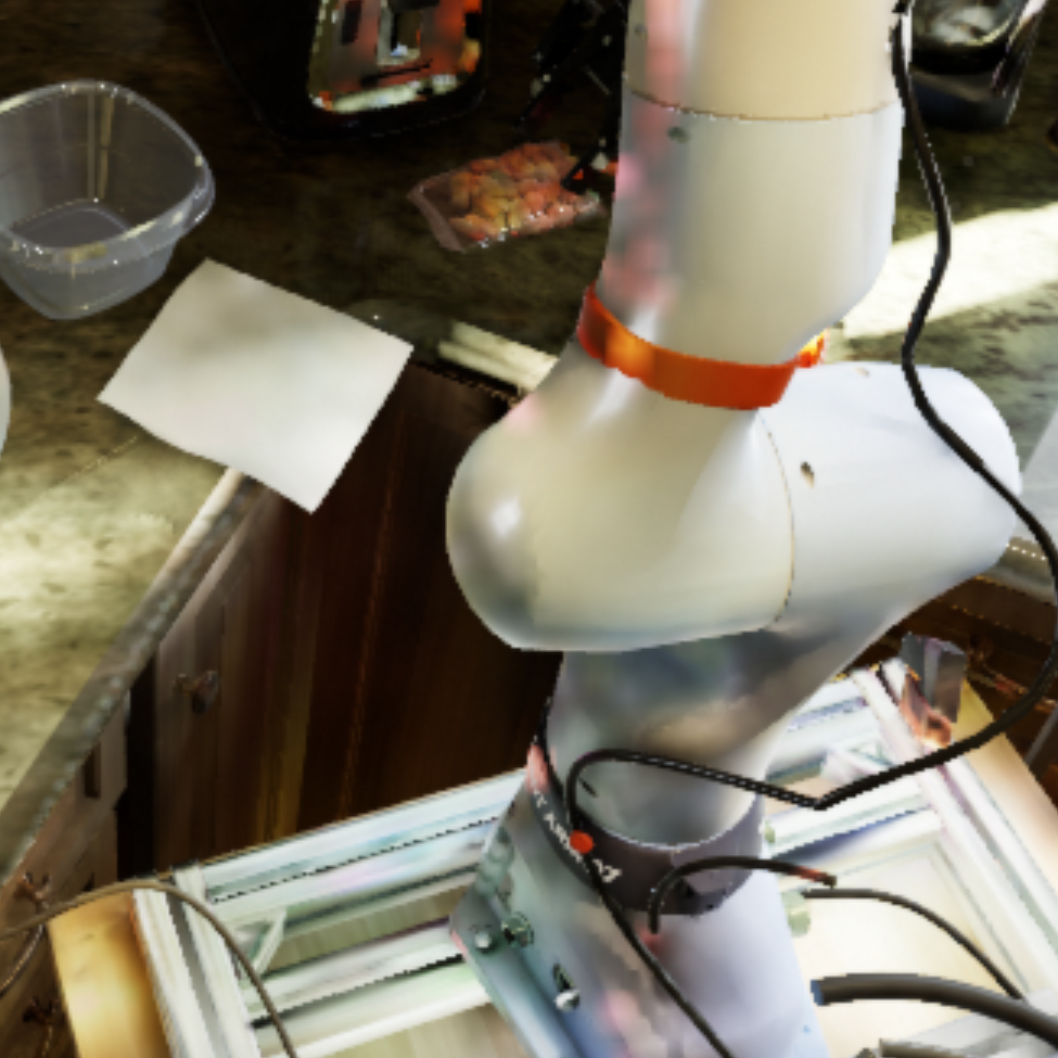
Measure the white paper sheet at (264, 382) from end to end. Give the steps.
Actual size ≈ 15.8 cm
Edge pixels: (149, 328), (363, 429)
Size in the image = sqrt((363 - 149)^2 + (429 - 328)^2) = 237 px
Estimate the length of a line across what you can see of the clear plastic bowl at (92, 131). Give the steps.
Actual size ≈ 15.7 cm
Edge pixels: (17, 94), (149, 283)
Size in the image = sqrt((149 - 17)^2 + (283 - 94)^2) = 231 px
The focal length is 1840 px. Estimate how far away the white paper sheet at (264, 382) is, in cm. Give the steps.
Depth = focal length * actual size / size in the image = 1840 * 15.8 / 237 = 122.7 cm
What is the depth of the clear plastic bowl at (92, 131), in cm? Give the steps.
Depth = focal length * actual size / size in the image = 1840 * 15.7 / 231 = 125.1 cm
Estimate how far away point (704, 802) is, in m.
0.874
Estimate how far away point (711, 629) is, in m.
0.775
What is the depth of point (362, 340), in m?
1.230
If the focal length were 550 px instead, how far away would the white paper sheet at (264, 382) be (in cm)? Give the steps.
Depth = focal length * actual size / size in the image = 550 * 15.8 / 237 = 36.7 cm
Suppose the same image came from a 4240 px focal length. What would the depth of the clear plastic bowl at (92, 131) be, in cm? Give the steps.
Depth = focal length * actual size / size in the image = 4240 * 15.7 / 231 = 288.2 cm
